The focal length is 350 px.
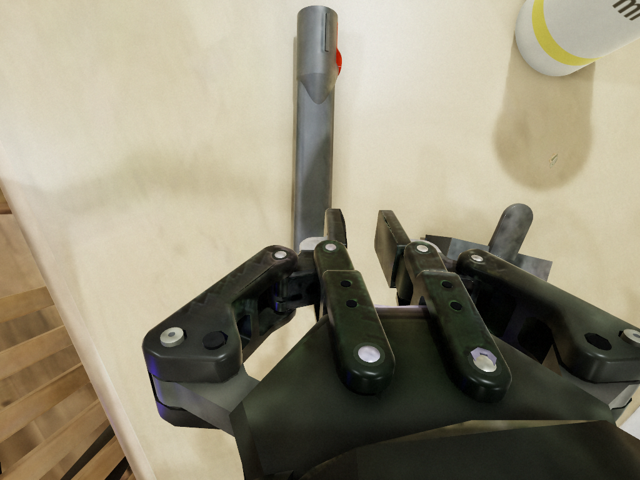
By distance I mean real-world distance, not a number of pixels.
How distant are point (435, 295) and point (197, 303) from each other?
0.066 m

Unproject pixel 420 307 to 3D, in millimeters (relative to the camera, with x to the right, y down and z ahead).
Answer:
(30, 20, 103)

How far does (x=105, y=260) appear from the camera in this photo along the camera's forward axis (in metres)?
0.308

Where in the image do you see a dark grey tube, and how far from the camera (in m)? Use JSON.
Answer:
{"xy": [313, 48], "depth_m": 0.277}

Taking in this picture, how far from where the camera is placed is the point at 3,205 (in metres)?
0.317

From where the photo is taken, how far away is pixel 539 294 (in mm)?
107

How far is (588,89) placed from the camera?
13.02 inches

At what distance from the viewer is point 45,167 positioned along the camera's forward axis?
11.83 inches

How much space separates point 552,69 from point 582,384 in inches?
13.00

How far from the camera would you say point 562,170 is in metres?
0.334

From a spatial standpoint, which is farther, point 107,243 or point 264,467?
point 107,243

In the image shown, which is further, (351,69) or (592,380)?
(351,69)

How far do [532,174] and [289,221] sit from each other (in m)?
0.234

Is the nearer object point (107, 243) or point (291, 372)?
point (291, 372)

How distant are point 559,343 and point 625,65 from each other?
14.92 inches

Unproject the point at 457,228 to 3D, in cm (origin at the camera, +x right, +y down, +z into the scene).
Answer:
(13.0, -1.1, 32.9)

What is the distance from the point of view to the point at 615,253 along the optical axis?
13.47 inches

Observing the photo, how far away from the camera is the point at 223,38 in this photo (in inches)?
12.00

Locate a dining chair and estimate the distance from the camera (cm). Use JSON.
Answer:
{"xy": [35, 469], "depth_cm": 29.5}
